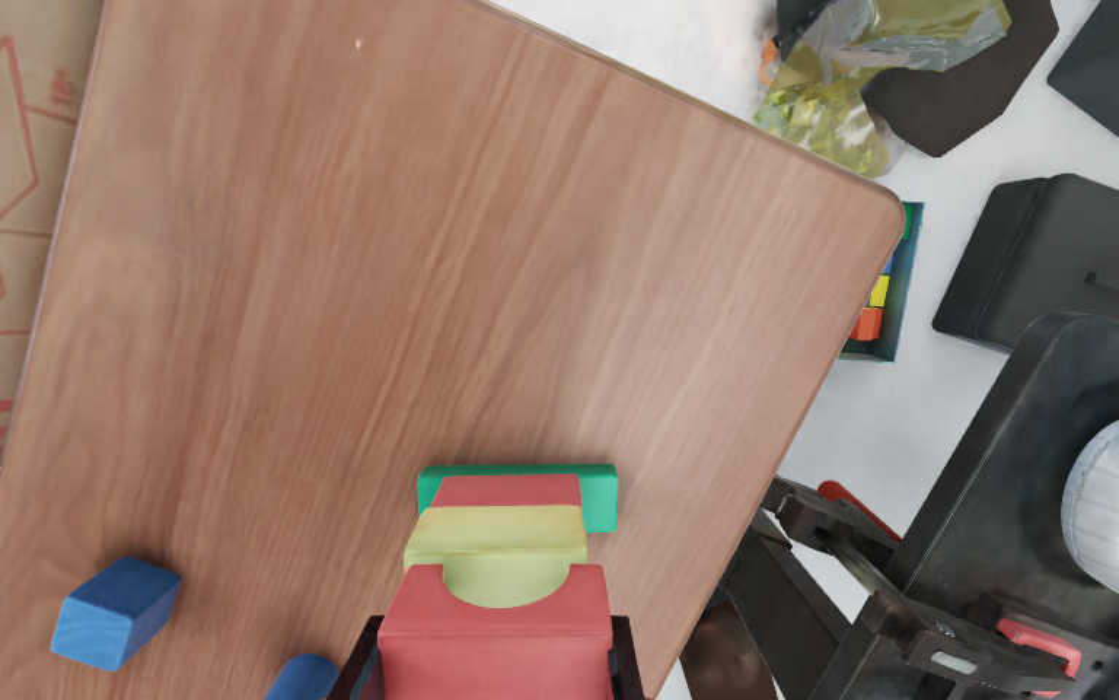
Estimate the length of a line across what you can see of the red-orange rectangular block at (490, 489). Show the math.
True size ≈ 6.0 cm
Endpoints: (438, 488), (581, 493)
Size in pixels = √((581 − 438)² + (493 − 488)²) = 143 px
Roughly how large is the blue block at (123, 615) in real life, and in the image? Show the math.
True size ≈ 4.5 cm
Endpoints: (66, 596), (161, 628)
Size in pixels = √((161 − 66)² + (628 − 596)²) = 100 px
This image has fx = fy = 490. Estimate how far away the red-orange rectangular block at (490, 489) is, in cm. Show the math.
Distance from the camera = focal length × true size / size in pixels = 490 × 6.0 / 143 = 20.6 cm
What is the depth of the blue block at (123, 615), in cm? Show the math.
Distance from the camera = focal length × true size / size in pixels = 490 × 4.5 / 100 = 22.1 cm
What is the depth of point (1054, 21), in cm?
79.9
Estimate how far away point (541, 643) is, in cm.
12.3
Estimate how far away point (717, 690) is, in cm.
111.4
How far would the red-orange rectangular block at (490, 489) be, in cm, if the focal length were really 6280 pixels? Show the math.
Distance from the camera = focal length × true size / size in pixels = 6280 × 6.0 / 143 = 263.5 cm
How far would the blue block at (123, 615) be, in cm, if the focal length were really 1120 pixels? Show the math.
Distance from the camera = focal length × true size / size in pixels = 1120 × 4.5 / 100 = 50.4 cm
